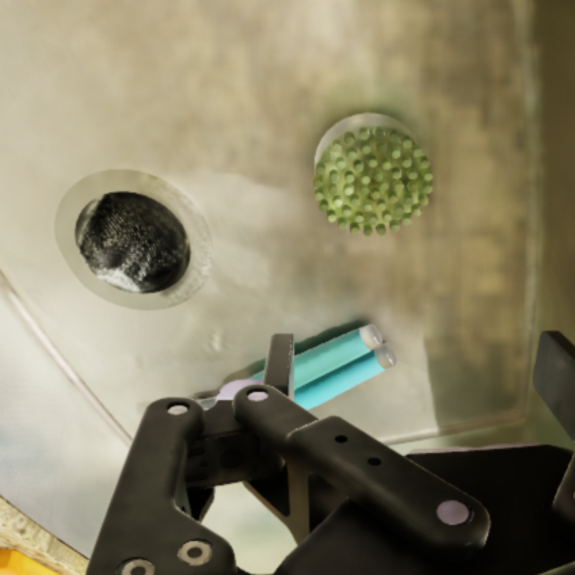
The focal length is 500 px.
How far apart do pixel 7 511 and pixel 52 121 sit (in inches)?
10.45

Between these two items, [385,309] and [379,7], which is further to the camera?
[385,309]

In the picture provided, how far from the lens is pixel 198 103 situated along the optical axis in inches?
10.42

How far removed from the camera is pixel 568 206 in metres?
0.231

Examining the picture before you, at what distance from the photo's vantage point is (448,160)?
0.275m

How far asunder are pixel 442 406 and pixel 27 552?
375 millimetres

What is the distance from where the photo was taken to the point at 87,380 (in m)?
0.414

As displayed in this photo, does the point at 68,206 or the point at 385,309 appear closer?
the point at 68,206

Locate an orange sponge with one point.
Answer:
(11, 567)

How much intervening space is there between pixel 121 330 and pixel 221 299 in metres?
0.091

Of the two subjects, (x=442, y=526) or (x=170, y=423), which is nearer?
(x=442, y=526)

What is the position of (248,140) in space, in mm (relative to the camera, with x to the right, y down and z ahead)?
(-23, -85, 278)

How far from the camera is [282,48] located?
9.52 inches

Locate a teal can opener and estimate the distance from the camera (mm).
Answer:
(341,369), 371 mm

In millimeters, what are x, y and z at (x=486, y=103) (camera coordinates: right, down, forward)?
(110, -104, 250)

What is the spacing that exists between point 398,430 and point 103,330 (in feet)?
0.909

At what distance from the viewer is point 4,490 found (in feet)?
0.968

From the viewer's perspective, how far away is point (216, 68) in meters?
0.251

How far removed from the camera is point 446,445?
0.427 meters

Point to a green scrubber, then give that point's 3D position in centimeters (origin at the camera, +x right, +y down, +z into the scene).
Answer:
[376, 186], at (4.7, -5.4, 25.7)
